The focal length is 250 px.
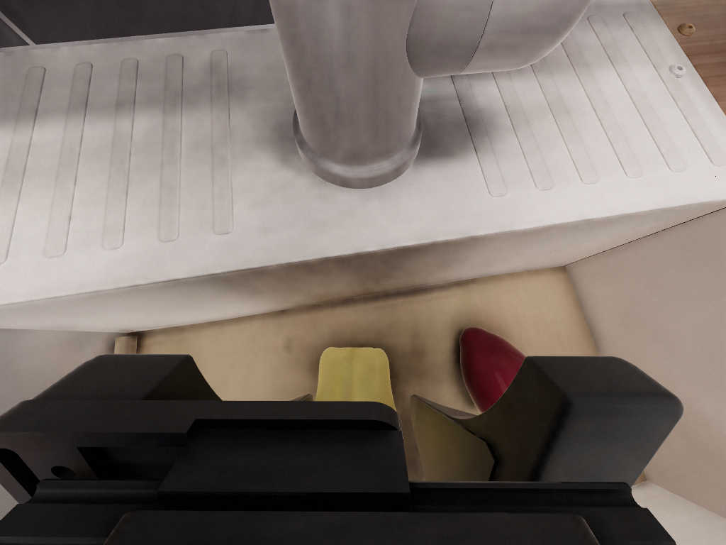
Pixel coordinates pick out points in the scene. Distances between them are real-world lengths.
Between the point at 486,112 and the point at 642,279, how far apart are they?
0.140 metres

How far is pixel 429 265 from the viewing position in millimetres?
127

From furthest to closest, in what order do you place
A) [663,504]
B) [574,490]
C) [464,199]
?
[663,504] → [464,199] → [574,490]

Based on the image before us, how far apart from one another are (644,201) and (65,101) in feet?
0.758

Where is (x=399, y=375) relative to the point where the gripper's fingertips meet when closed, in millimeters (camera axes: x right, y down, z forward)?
(25, -7, 20)

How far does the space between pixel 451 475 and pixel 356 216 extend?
95mm

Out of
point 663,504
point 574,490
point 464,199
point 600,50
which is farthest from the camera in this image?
point 663,504

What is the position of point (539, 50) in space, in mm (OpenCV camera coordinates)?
(44, -55, 63)

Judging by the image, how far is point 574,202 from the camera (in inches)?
3.75

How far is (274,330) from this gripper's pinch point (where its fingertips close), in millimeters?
78

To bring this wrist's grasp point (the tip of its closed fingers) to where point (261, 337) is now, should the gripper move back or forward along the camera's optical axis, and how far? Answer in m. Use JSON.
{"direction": "forward", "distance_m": 0.031}

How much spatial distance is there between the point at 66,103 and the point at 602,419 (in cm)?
19.3

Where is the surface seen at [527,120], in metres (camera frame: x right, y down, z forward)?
(0.068, -0.063, 0.104)

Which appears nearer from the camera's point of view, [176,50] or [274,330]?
[176,50]

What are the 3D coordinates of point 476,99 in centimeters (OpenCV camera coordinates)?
(4.8, -7.3, 10.7)

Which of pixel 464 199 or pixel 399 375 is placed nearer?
pixel 464 199

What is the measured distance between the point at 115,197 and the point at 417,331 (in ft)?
0.546

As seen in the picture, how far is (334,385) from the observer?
0.130 metres

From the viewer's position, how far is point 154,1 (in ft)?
0.332

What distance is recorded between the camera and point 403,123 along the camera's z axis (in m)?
0.078

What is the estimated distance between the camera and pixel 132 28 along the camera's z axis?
0.108 meters

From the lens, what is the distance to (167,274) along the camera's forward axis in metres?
0.085

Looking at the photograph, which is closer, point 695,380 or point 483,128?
point 483,128

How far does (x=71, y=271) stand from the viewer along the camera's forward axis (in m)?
0.084

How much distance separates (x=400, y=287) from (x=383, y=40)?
136 millimetres

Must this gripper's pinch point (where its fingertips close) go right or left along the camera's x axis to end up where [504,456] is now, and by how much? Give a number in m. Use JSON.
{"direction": "right", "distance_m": 0.033}

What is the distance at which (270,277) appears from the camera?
104 millimetres
